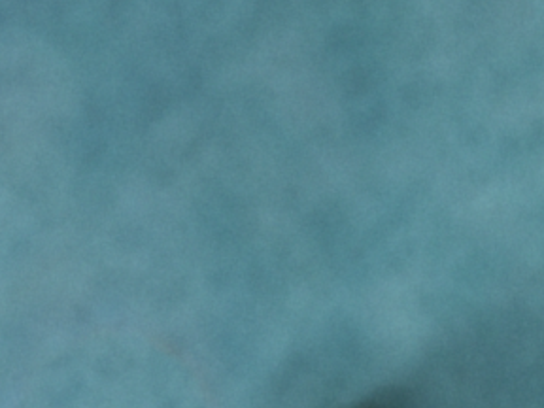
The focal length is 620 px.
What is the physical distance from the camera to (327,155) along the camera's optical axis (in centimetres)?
20.3

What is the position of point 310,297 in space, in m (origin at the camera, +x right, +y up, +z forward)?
(0.014, -0.031, 0.206)

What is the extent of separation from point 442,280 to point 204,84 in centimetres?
10.2

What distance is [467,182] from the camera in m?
0.199

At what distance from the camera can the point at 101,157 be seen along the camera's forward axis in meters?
0.210

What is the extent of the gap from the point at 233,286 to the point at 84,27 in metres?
0.099

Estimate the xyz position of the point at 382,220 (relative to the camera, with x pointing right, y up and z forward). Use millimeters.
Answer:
(37, -5, 203)

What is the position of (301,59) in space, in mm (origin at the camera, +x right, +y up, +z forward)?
(10, 48, 202)

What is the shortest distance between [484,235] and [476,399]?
55 mm

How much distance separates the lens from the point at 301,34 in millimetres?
201

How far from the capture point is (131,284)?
0.212 m

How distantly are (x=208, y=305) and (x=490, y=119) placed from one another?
0.112m

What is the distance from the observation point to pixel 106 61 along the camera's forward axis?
20.8 cm

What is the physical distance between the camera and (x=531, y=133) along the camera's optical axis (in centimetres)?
19.6

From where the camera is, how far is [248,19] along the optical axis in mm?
203

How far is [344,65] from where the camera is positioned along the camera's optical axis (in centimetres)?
20.1
